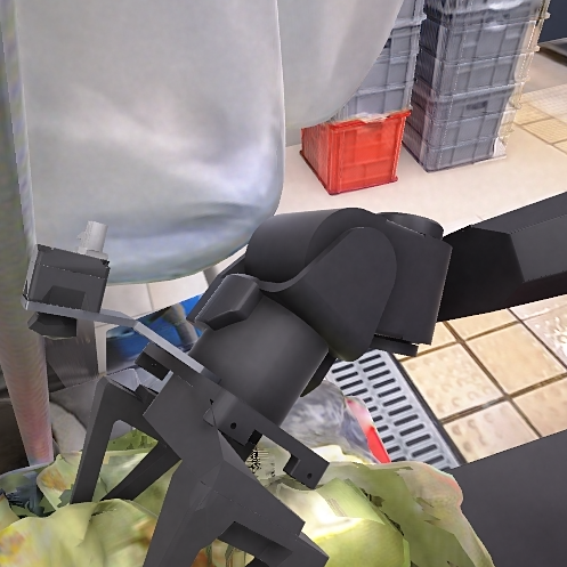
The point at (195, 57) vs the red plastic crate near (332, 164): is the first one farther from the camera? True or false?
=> false
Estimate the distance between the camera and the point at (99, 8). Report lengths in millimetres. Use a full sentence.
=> In this image, the depth of the point at (99, 8) is roughly 205 millimetres.
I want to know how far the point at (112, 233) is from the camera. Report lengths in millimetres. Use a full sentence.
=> The camera sees the point at (112, 233) at a depth of 264 millimetres.
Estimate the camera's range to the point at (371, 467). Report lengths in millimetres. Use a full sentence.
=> Along the camera's viewing axis, the point at (371, 467) is 277 millimetres out.
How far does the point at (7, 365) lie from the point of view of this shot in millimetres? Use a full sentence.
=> The z-distance from the camera to the point at (7, 365) is 289 millimetres.
